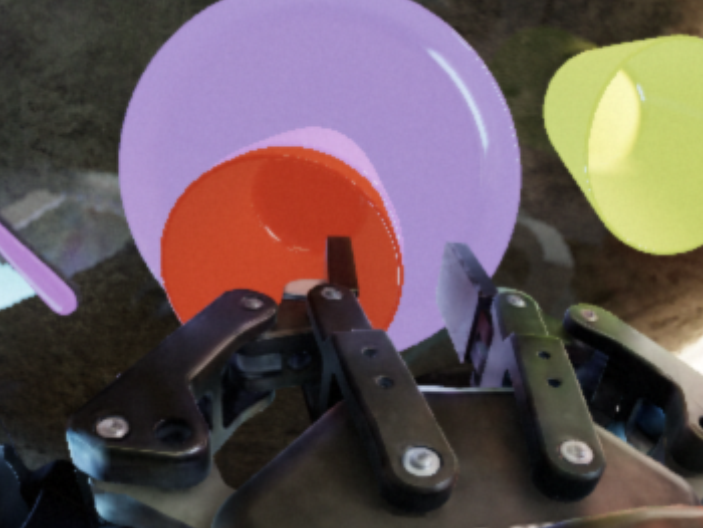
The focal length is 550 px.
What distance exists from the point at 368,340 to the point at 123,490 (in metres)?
0.051

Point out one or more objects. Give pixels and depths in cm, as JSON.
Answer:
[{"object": "purple cup", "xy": [328, 149], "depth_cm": 16.6}, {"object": "yellow-green cup", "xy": [675, 185], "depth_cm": 20.3}]

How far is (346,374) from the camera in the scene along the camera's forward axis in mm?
93

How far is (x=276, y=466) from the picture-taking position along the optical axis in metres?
0.080

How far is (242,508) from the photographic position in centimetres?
7.1

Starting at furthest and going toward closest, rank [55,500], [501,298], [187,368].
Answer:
[55,500], [501,298], [187,368]

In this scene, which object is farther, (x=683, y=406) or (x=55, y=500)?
(x=55, y=500)

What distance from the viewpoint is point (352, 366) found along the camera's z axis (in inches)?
3.69

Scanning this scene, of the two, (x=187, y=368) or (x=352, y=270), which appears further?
(x=352, y=270)

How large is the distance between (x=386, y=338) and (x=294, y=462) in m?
0.032

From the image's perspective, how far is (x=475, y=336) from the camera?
0.468ft

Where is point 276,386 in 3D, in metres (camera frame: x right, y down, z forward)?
(-0.017, 0.029, 0.125)

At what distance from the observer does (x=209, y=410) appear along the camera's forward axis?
104 mm

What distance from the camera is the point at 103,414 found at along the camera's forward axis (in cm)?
8.0

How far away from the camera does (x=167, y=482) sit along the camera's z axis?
0.077m

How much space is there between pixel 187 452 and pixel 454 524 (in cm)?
4.1

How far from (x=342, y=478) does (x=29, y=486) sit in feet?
1.334

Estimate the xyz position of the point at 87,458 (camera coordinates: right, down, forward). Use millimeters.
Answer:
(-40, 31, 75)
